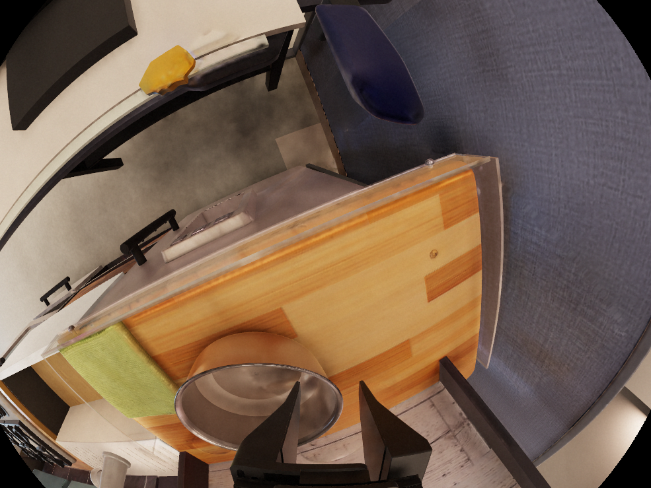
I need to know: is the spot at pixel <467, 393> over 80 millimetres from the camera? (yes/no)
Yes.
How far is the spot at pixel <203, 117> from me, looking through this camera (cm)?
54.0 centimetres.
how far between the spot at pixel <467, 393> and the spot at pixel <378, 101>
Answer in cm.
25.7 centimetres.
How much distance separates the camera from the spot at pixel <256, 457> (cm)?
8.1 centimetres.
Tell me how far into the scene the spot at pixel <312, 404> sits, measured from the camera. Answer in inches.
7.2 inches.
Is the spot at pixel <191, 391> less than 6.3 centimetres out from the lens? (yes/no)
No.
